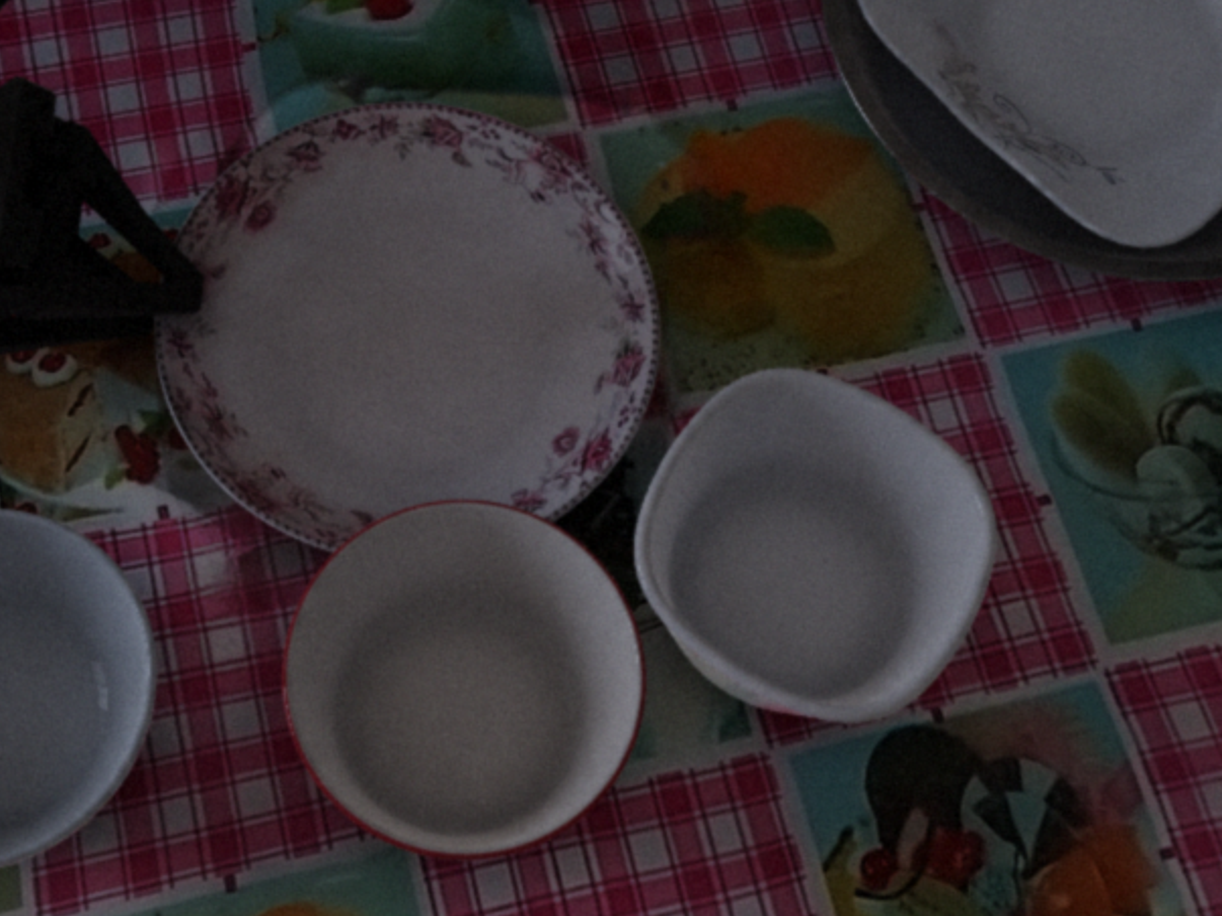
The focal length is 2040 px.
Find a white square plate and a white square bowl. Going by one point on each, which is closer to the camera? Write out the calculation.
White square plate: pixel (1014, 3), depth: about 83.5 cm
White square bowl: pixel (809, 562), depth: about 72.0 cm
Depths: 72.0 < 83.5
Closer to the camera: white square bowl
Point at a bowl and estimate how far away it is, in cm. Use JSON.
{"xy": [7, 698], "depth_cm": 68.2}
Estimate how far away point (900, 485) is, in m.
0.706
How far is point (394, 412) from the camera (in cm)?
73.9
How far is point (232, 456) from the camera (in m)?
0.710
